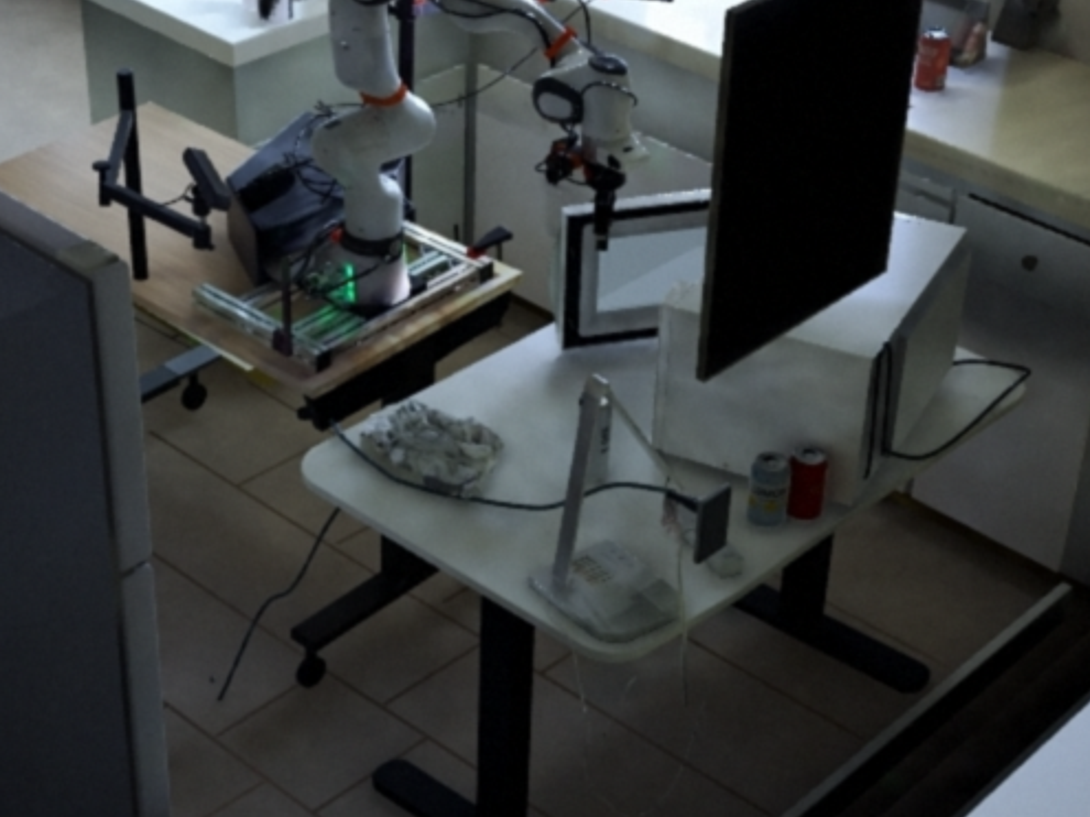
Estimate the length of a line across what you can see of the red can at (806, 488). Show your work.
Physical size: about 13.1 cm
Edge pixels: (805, 521), (809, 445)
Apparent size = sqrt((809 - 805)^2 + (521 - 445)^2) = 76 px
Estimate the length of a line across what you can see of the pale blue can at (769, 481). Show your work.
Physical size: about 13.1 cm
Edge pixels: (764, 528), (773, 451)
Apparent size = sqrt((773 - 764)^2 + (528 - 451)^2) = 78 px
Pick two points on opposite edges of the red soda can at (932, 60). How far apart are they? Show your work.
Physical size: about 13.4 cm
Edge pixels: (928, 92), (937, 29)
Apparent size = sqrt((937 - 928)^2 + (92 - 29)^2) = 64 px
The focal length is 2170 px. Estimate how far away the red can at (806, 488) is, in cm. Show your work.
Depth = focal length * physical size / apparent size = 2170 * 13.1 / 76 = 374.0 cm
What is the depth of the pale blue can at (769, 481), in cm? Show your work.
Depth = focal length * physical size / apparent size = 2170 * 13.1 / 78 = 364.4 cm
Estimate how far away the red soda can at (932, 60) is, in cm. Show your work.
Depth = focal length * physical size / apparent size = 2170 * 13.4 / 64 = 454.3 cm
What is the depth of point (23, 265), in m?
2.867
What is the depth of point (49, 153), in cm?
486.4
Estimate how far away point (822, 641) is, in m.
4.589
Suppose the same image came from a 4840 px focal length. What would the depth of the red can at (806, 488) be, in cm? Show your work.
Depth = focal length * physical size / apparent size = 4840 * 13.1 / 76 = 834.3 cm
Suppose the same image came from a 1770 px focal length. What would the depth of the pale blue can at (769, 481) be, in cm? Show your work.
Depth = focal length * physical size / apparent size = 1770 * 13.1 / 78 = 297.3 cm
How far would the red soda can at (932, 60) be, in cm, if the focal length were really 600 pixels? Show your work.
Depth = focal length * physical size / apparent size = 600 * 13.4 / 64 = 125.6 cm
